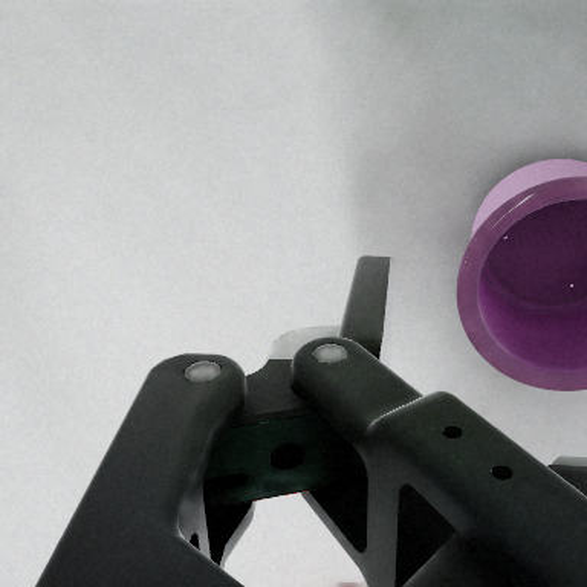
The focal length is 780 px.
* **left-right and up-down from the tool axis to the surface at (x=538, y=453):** right 8 mm; down 92 mm
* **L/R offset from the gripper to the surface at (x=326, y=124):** left 60 mm
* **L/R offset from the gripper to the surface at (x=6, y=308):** left 164 mm
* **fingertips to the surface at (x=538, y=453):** 109 mm
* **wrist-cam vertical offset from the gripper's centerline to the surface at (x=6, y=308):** down 41 mm
